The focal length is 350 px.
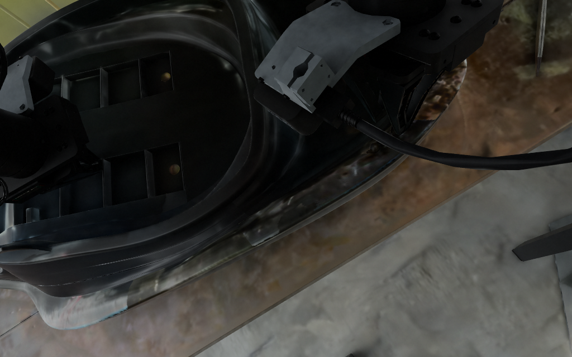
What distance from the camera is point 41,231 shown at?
15.88 inches

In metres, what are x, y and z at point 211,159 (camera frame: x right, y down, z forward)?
(-0.085, -0.021, 0.405)

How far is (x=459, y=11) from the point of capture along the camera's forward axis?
19.8 cm

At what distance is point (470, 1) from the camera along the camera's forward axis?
20.0 cm

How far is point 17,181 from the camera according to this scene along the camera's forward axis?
0.32 m

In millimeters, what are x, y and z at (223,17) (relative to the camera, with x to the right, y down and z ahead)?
(-72, -184, 404)

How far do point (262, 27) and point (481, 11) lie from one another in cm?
24.8

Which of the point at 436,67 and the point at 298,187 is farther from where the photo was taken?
the point at 298,187

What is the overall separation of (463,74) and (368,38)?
0.629ft

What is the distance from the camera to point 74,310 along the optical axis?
39.4 cm

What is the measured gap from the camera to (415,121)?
30.1 centimetres

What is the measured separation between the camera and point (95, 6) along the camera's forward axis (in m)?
0.44

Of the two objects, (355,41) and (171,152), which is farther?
(171,152)

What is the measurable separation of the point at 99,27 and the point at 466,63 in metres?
0.44

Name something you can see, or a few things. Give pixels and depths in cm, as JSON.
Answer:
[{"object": "thin flat strip", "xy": [539, 24], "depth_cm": 40.6}]

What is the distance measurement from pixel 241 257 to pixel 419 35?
9.20 inches

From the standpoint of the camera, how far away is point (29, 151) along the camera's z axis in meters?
0.30
